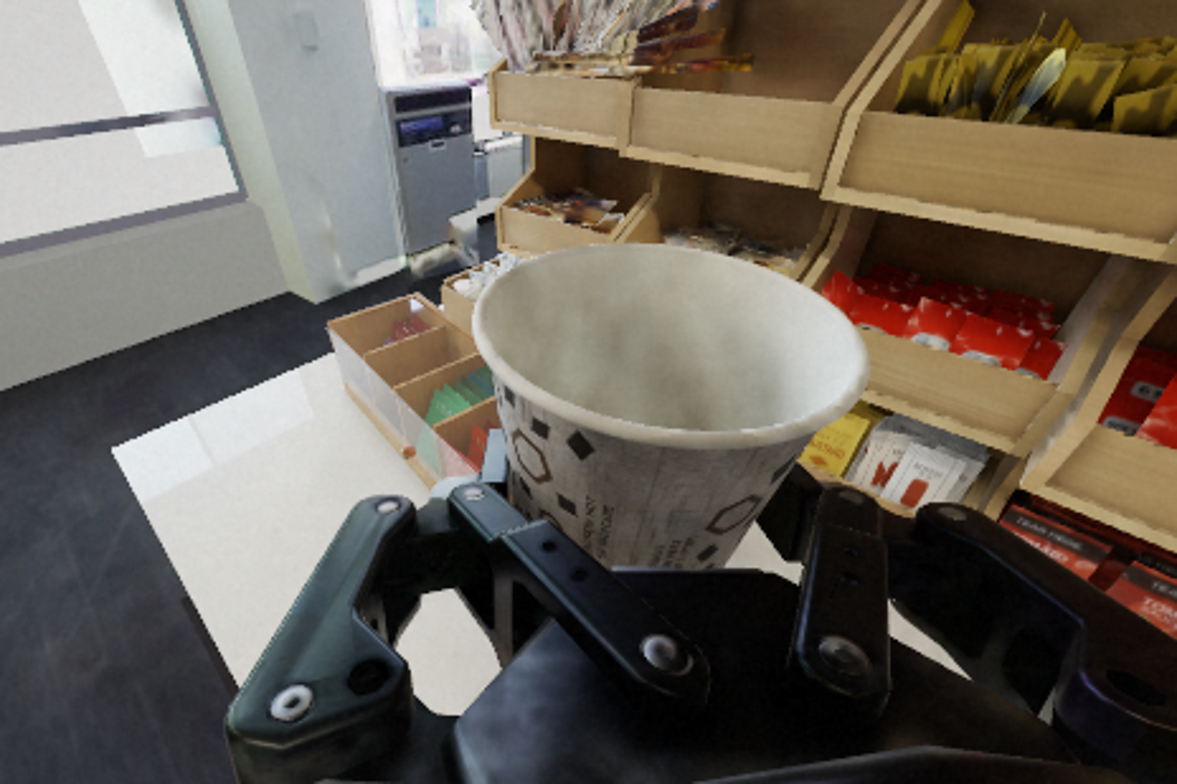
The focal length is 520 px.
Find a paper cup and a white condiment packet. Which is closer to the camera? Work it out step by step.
Paper cup: pixel (701, 384), depth ≈ 16.7 cm
White condiment packet: pixel (924, 483), depth ≈ 40.0 cm
Compare the depths: 16.7 < 40.0
Closer to the camera: paper cup
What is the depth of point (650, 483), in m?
0.101
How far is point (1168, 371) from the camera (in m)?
0.320
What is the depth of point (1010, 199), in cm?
27.6
